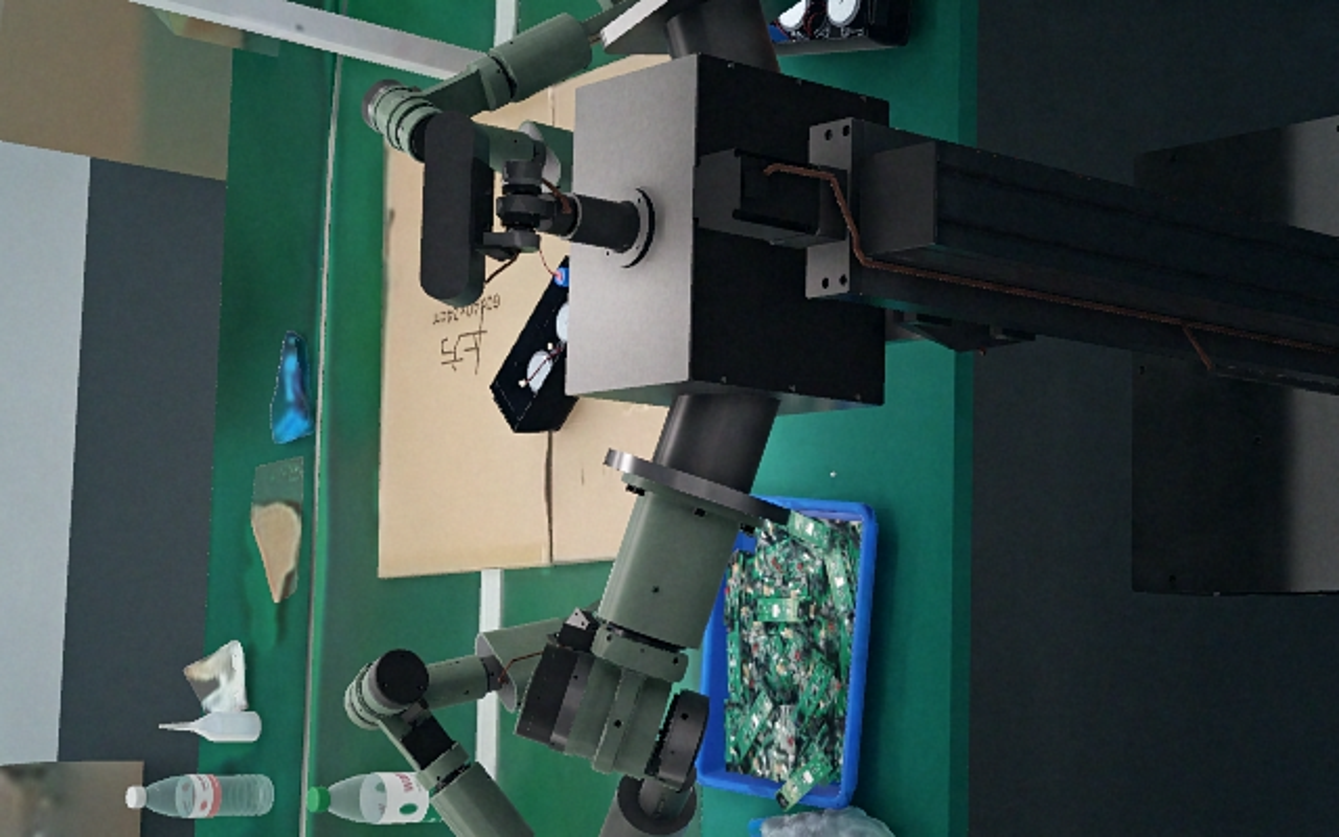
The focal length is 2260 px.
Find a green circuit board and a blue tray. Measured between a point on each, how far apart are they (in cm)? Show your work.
Green circuit board: at (842, 605), depth ≈ 245.5 cm
Blue tray: at (833, 792), depth ≈ 245.3 cm
Gap in the image plane ≈ 20.2 cm
Depth gap = 245.5 - 245.3 = 0.2 cm
Distance = √(gap in the image plane² + depth gap²) = √(20.2² + 0.2²) = 20.2 cm
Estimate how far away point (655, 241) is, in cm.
187.4
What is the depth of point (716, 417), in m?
1.910
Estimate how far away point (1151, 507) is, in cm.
267.1
